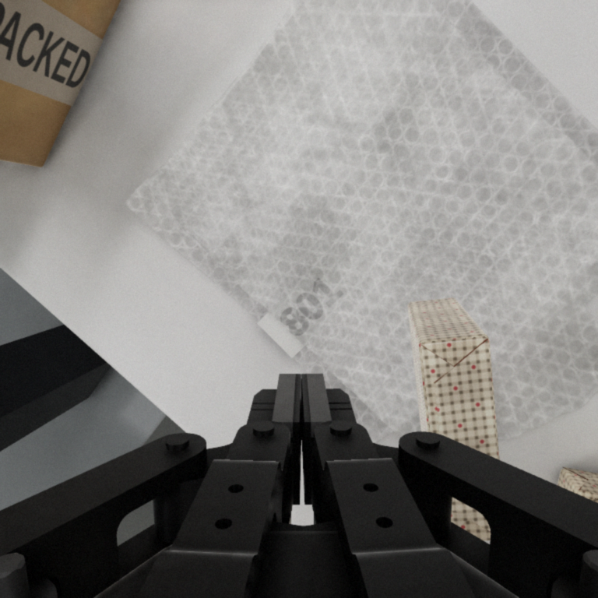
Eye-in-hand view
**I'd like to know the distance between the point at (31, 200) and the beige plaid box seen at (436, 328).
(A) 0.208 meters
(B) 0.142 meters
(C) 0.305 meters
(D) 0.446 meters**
(C) 0.305 meters

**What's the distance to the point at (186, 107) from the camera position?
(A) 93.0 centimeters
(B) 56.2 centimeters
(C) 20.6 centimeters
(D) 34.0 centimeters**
(D) 34.0 centimeters

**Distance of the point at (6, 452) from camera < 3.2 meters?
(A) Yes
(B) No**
(A) Yes

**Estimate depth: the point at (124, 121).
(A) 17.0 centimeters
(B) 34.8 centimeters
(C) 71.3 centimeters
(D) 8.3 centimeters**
(B) 34.8 centimeters

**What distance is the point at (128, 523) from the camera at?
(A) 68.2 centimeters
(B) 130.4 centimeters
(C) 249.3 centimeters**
(B) 130.4 centimeters

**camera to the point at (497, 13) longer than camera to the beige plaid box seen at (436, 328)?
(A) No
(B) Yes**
(B) Yes

